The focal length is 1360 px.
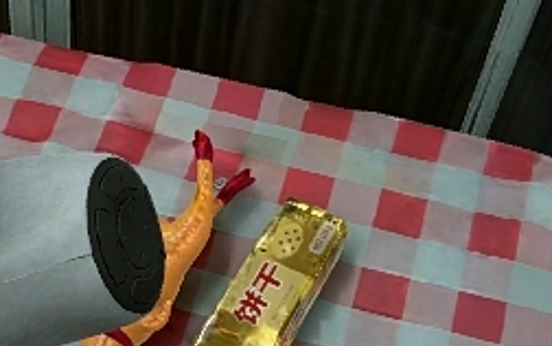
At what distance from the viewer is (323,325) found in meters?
1.070

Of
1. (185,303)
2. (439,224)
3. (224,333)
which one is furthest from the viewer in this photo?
(439,224)

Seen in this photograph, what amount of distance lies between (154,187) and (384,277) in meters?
0.204

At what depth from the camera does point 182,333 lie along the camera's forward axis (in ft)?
3.452

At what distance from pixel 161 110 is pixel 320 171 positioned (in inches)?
5.88

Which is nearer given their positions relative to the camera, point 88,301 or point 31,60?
point 88,301

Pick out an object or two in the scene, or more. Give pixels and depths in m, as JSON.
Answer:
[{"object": "yellow wrapped snack pack", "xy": [246, 331], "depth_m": 1.006}]

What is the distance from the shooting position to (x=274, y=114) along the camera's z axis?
1.188 metres

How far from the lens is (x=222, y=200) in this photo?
1096mm

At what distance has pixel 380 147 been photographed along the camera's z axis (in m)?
1.179

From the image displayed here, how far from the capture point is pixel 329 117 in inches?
46.96

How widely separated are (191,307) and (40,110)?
0.745ft

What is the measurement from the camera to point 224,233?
1.110 m

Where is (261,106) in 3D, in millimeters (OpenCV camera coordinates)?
(-13, -59, 1192)

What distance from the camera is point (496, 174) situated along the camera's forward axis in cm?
117.5

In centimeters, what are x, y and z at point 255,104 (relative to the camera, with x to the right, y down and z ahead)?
(-1.8, -6.1, 119.3)

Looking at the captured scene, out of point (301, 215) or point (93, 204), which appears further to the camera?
point (301, 215)

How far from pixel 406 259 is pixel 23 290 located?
1.998 ft
